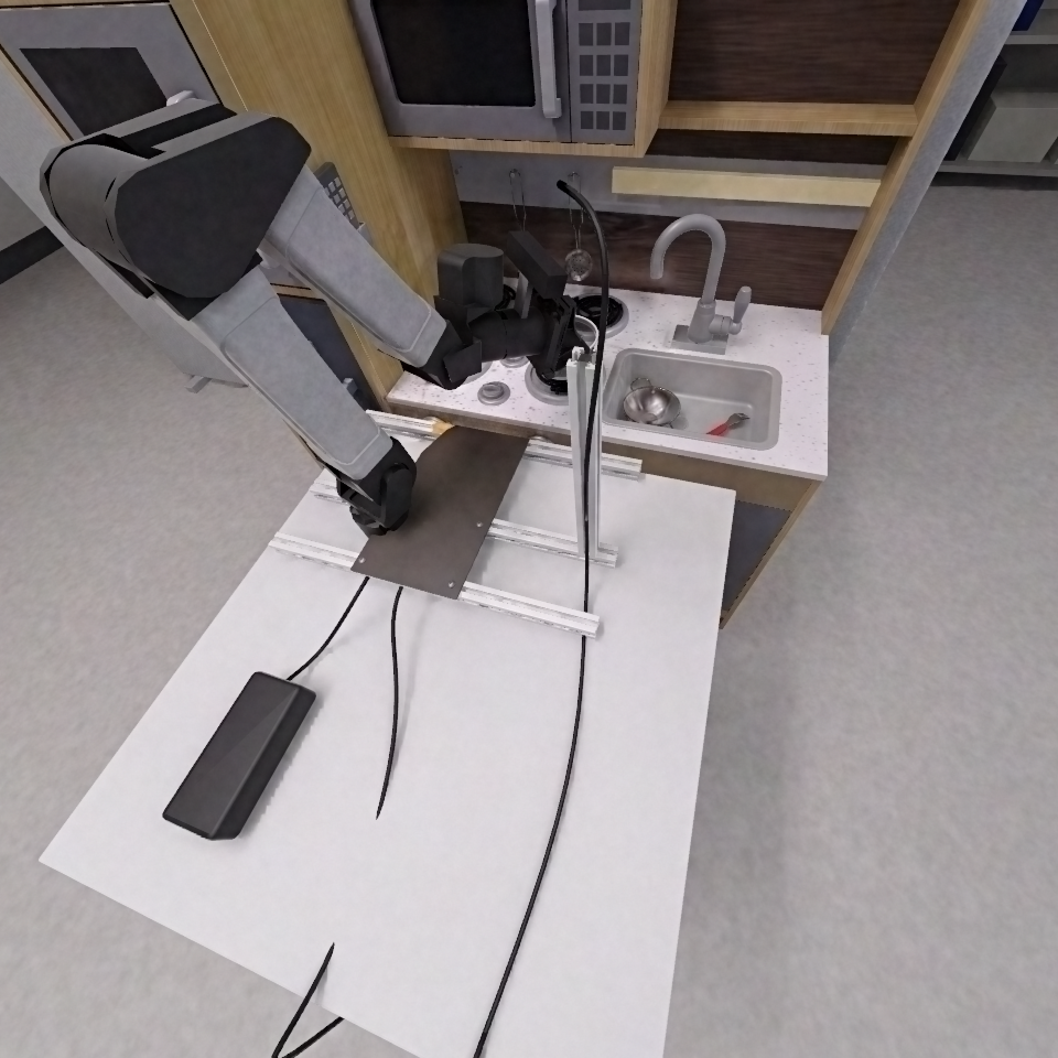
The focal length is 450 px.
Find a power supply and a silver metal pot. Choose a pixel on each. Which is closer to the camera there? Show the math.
Power supply: at (231, 770), depth ≈ 39.6 cm
Silver metal pot: at (658, 413), depth ≈ 78.7 cm
Compare the depths: 39.6 < 78.7
Closer to the camera: power supply
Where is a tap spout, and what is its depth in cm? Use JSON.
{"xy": [660, 247], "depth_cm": 63.6}
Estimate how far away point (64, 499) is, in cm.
150.5
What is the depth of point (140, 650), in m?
1.20
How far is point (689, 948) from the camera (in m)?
0.82
